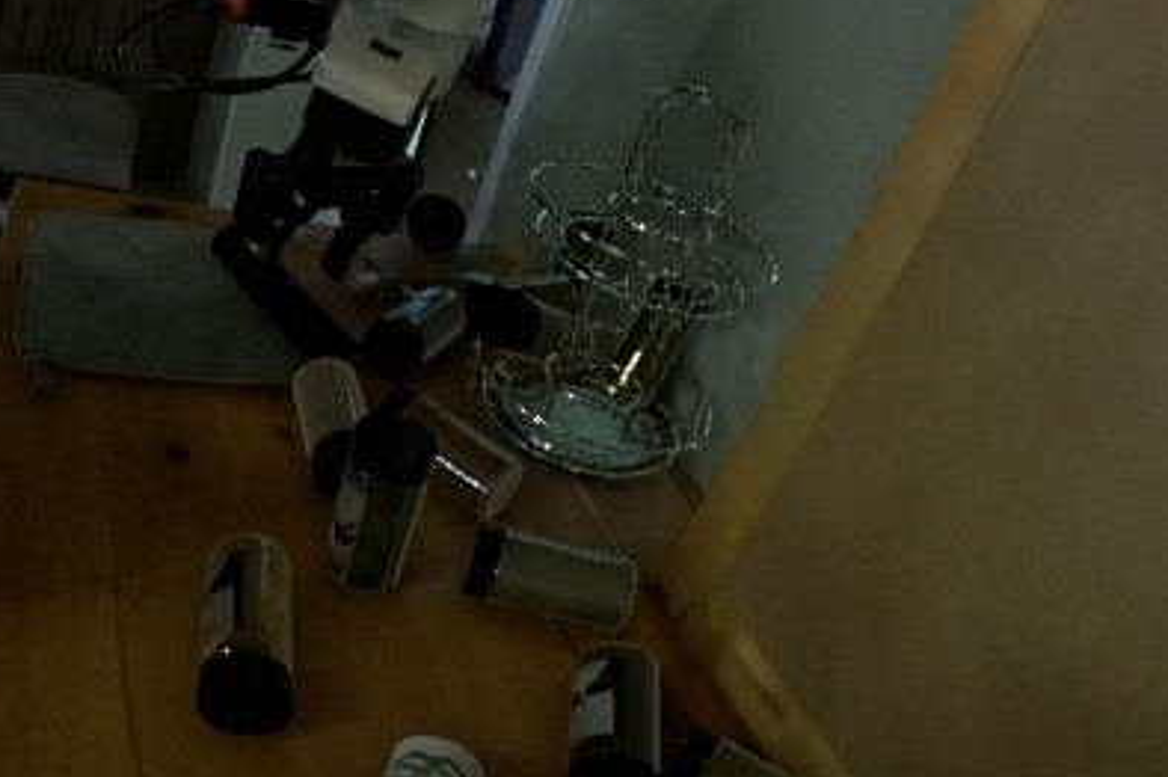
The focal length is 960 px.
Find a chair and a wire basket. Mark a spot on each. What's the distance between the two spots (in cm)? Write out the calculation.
Chair: pixel (19, 129), depth: about 150.2 cm
Wire basket: pixel (597, 434), depth: about 69.1 cm
Gap in the image plane: about 129.4 cm
Depth gap = 150.2 - 69.1 = 81.1 cm
Distance = sqrt(gap in the image plane^2 + depth gap^2) = sqrt(129.4^2 + 81.1^2) = 152.7 cm
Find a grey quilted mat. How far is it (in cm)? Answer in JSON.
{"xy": [125, 303], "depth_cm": 57.7}
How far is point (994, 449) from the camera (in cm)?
40.6
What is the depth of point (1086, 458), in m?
0.37
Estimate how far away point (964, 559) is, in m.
0.41
